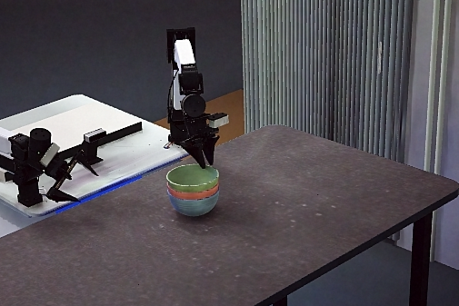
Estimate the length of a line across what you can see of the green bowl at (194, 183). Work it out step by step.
Physical size ≈ 15.2 cm
Edge pixels: (166, 178), (218, 178)
Size in pixels = 218 − 166 = 52 px
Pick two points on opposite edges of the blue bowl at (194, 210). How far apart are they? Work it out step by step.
Physical size ≈ 12.8 cm
Edge pixels: (171, 203), (217, 200)
Size in pixels = √((217 − 171)² + (203 − 200)²) = 46 px
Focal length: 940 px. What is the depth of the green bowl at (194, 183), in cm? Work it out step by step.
Depth = focal length × physical size / size in pixels = 940 × 15.2 / 52 = 274.8 cm
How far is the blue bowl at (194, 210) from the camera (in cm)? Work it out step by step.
Depth = focal length × physical size / size in pixels = 940 × 12.8 / 46 = 261.6 cm
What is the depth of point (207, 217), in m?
2.666
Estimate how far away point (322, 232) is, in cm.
253.8
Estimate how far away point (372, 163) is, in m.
2.906
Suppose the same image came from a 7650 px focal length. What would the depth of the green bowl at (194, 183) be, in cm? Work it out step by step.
Depth = focal length × physical size / size in pixels = 7650 × 15.2 / 52 = 2236.2 cm
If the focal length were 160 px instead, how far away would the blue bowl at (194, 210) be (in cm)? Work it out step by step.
Depth = focal length × physical size / size in pixels = 160 × 12.8 / 46 = 44.5 cm
